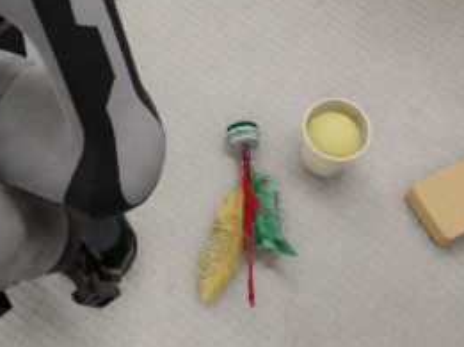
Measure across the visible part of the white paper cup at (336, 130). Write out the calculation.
Physical size ≈ 8.1 cm
Edges: (336, 97), (336, 172)
Apparent size = 172 - 97 = 75 px
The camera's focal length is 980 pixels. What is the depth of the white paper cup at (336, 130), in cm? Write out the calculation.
Depth = focal length * physical size / apparent size = 980 * 8.1 / 75 = 105.8 cm
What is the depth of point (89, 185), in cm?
68.4
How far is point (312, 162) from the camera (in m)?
1.068
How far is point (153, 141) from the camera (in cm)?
70.8
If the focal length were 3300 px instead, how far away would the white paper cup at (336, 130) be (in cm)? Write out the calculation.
Depth = focal length * physical size / apparent size = 3300 * 8.1 / 75 = 356.4 cm
